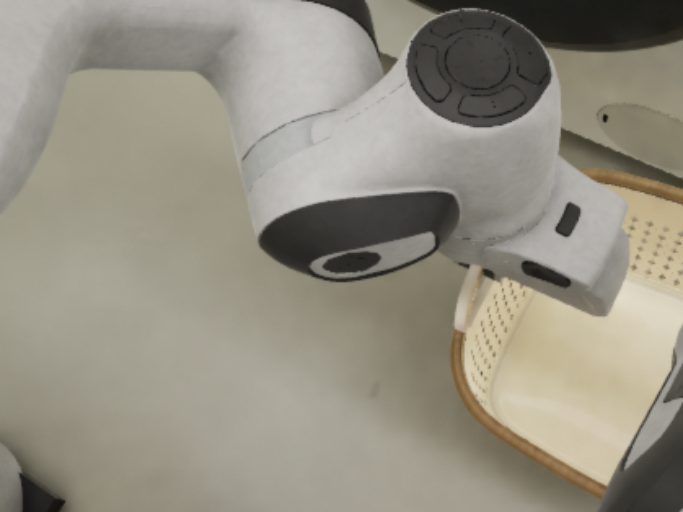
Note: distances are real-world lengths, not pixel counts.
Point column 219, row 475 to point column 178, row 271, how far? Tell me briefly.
About 0.219 m, straight-line.
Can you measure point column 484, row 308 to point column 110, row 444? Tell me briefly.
It comes to 0.422 m.
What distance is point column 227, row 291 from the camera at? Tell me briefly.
I'd estimate 0.998 m.
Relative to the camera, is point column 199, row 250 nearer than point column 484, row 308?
No
